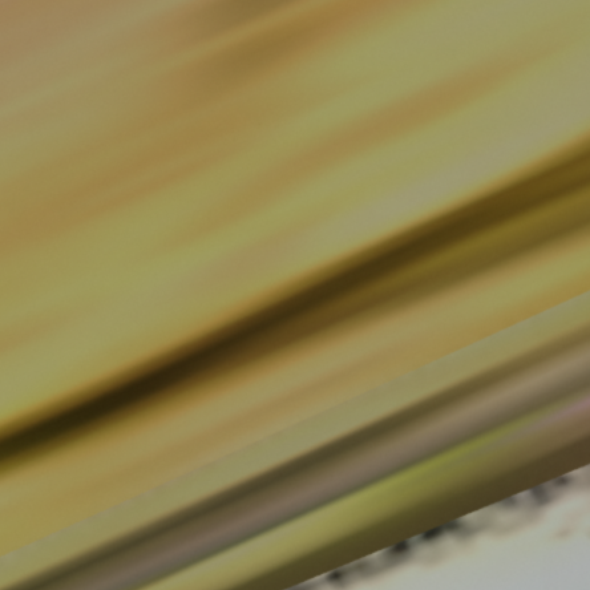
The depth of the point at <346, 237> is 58.3 cm.
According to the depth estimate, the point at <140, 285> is 58.1 cm from the camera.
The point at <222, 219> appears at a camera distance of 58.6 cm.
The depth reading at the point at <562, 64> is 59.7 cm.
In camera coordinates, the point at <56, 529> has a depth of 56.2 cm.
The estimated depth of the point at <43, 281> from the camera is 58.2 cm.
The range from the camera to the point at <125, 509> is 56.5 cm.
